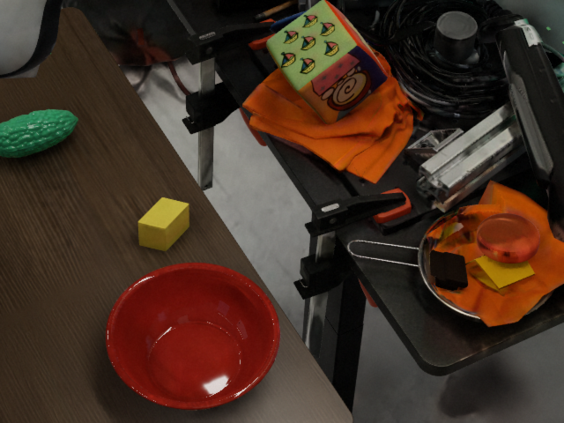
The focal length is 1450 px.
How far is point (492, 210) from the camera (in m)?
1.406
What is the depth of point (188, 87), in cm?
249.7
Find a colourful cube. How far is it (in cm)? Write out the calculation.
Pixel: (347, 75)
Edges: (291, 15), (359, 103)
Size in the image = √((359 - 291)² + (103 - 15)²) = 111 px
Real size ≈ 11.4 cm
Distance from the camera = focal length · real size / size in the image = 1450 · 11.4 / 111 = 148.9 cm
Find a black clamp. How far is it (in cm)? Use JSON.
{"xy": [323, 265], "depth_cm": 143.4}
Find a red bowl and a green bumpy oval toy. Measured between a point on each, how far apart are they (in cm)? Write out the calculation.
Red bowl: pixel (198, 337), depth ≈ 137.9 cm
Green bumpy oval toy: pixel (41, 122), depth ≈ 149.6 cm
Gap in the image plane ≈ 27.0 cm
Depth gap = 149.6 - 137.9 = 11.7 cm
Distance = √(gap in the image plane² + depth gap²) = √(27.0² + 11.7²) = 29.4 cm
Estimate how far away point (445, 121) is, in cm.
150.0
